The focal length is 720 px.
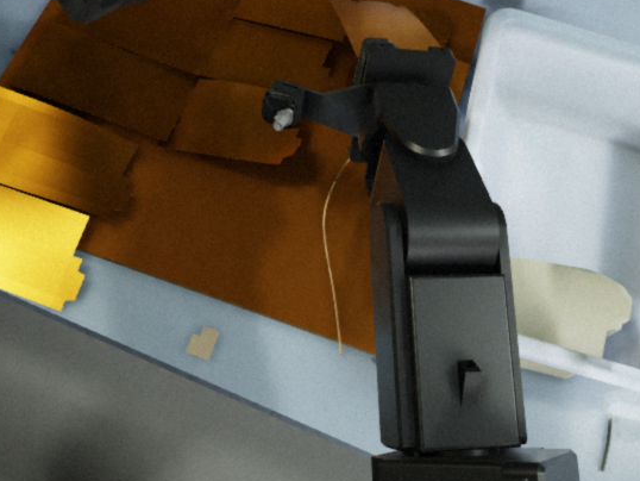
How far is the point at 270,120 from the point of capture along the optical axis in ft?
1.788

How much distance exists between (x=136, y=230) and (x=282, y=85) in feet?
0.621

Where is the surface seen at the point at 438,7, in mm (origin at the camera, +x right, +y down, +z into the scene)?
(128, -251, 776)

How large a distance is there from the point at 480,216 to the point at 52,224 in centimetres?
36.5

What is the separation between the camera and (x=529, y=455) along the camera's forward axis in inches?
16.11

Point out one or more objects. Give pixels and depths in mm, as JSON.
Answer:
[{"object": "small beige scrap", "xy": [204, 343], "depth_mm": 600}]

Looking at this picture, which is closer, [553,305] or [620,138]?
[553,305]

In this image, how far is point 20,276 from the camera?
1.963ft

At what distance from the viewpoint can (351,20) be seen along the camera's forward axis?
65.6cm

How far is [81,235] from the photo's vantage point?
1.984 feet

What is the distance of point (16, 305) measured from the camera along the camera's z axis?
52.46 inches

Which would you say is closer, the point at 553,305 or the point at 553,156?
the point at 553,305

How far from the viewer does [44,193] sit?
613 mm

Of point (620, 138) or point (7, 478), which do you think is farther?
point (7, 478)

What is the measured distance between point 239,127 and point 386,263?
0.271 metres

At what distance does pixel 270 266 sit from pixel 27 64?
0.299 metres

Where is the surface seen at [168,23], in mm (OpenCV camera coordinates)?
(-152, -217, 716)

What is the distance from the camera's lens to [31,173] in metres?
0.618
